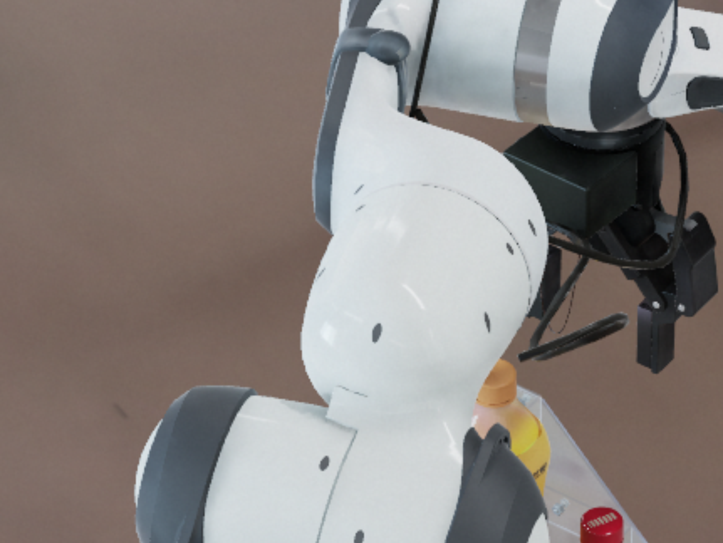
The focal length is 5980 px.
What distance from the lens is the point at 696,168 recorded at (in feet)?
14.292

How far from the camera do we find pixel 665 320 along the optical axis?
140.76 inches

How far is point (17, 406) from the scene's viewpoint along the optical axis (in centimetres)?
416.0

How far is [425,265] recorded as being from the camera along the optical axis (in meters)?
3.094

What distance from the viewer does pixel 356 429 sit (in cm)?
309.1

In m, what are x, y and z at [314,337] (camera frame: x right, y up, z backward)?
(-0.024, -0.034, -3.097)

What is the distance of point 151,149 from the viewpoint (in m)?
4.379

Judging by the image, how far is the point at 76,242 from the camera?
14.101 feet

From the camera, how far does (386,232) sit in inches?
122.60

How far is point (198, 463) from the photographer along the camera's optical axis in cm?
308.2

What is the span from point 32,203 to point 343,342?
50.07 inches

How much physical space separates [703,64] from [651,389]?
2.346 ft

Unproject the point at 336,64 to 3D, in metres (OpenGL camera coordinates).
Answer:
(-0.014, 0.115, -3.319)

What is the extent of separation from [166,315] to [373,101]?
3.248 ft

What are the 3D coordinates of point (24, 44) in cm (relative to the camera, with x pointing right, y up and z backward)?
(-25.3, 17.0, -447.8)
